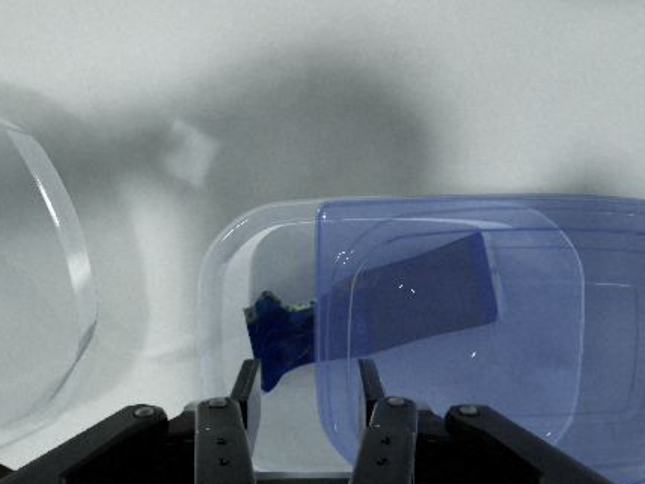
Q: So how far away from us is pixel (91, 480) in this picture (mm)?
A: The estimated depth of pixel (91, 480) from the camera is 131 mm.
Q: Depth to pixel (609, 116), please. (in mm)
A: The distance between the lens and pixel (609, 116) is 290 mm.
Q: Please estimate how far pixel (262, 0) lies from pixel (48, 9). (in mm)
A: The distance of pixel (262, 0) from pixel (48, 9) is about 102 mm.
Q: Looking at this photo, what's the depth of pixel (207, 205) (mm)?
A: Looking through the camera, pixel (207, 205) is about 292 mm away.
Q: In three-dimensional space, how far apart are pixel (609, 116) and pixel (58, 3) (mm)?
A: Pixel (609, 116) and pixel (58, 3) are 273 mm apart.
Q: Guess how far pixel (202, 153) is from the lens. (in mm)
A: Pixel (202, 153) is at a depth of 288 mm.
